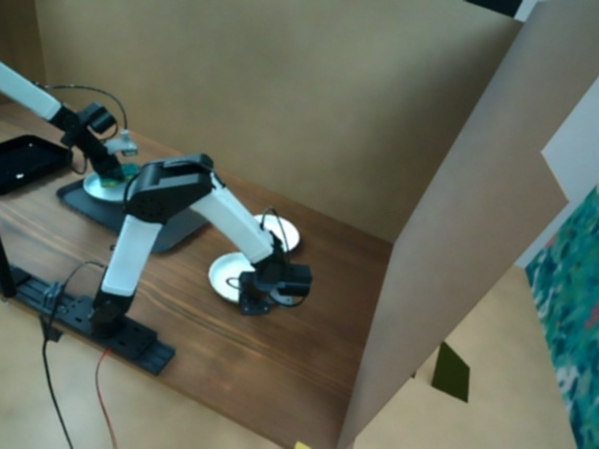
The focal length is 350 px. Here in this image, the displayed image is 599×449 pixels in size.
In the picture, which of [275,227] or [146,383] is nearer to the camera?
[275,227]

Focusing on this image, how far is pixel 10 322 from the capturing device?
1551 mm

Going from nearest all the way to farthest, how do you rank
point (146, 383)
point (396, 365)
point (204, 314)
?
point (396, 365) < point (204, 314) < point (146, 383)

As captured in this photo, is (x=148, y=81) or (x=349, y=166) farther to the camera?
(x=148, y=81)

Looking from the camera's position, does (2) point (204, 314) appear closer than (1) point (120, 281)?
No

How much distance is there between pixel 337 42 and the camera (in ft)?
3.46

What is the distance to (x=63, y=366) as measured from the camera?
57.44 inches

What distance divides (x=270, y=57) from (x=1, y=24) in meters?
0.99

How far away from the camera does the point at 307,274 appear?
75.5cm

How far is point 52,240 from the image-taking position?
0.96m

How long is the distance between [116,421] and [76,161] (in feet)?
3.13

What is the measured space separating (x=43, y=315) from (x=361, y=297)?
2.570ft

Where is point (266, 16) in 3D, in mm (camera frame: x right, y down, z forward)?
(-99, -641, 1095)

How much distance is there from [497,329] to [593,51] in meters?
2.18

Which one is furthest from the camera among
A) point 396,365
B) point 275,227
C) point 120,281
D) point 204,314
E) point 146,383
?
point 146,383

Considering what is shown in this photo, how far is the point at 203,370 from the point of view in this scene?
2.543 feet

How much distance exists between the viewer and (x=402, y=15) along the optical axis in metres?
0.96

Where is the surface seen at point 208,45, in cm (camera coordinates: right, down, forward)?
(-30.4, -60.4, 120.8)

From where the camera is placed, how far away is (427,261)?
2.285 feet

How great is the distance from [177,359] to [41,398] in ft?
3.14

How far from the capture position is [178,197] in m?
0.55

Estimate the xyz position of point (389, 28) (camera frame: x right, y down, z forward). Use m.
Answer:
(0.256, -0.554, 0.988)

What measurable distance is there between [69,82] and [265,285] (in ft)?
4.48
